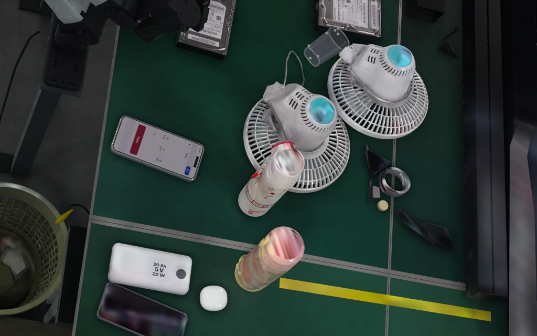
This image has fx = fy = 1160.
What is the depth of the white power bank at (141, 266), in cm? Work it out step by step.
True size: about 15.1 cm
Endpoints: (110, 261), (190, 276)
Size in pixels = sqrt((190 - 110)^2 + (276 - 261)^2) = 81 px
Distance = focal length * true size / size in pixels = 1160 * 15.1 / 81 = 216.2 cm
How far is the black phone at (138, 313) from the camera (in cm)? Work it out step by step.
True size: about 16.4 cm
Endpoints: (101, 298), (183, 333)
Size in pixels = sqrt((183 - 101)^2 + (333 - 298)^2) = 89 px
Distance = focal length * true size / size in pixels = 1160 * 16.4 / 89 = 213.8 cm
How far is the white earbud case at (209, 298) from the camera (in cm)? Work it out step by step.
True size: about 5.2 cm
Endpoints: (199, 298), (227, 298)
Size in pixels = 227 - 199 = 28 px
Distance = focal length * true size / size in pixels = 1160 * 5.2 / 28 = 215.4 cm
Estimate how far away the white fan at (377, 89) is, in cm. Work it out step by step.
True size: about 18.6 cm
Endpoints: (376, 138), (379, 46)
Size in pixels = sqrt((379 - 376)^2 + (138 - 46)^2) = 92 px
Distance = focal length * true size / size in pixels = 1160 * 18.6 / 92 = 234.5 cm
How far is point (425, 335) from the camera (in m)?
2.297
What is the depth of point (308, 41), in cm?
243.7
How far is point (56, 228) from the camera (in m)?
2.638
